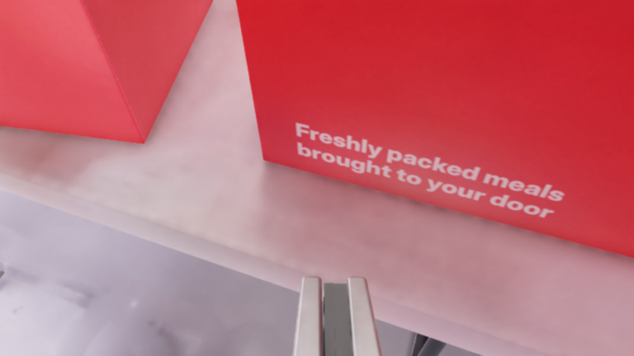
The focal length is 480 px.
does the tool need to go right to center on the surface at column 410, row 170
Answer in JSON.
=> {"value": true}
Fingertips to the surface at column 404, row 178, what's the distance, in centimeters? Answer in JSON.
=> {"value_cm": 26.8}
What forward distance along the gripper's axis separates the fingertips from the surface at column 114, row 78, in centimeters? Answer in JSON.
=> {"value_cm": 26.7}
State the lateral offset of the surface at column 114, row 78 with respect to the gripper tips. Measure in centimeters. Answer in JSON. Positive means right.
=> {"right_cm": -15.4}
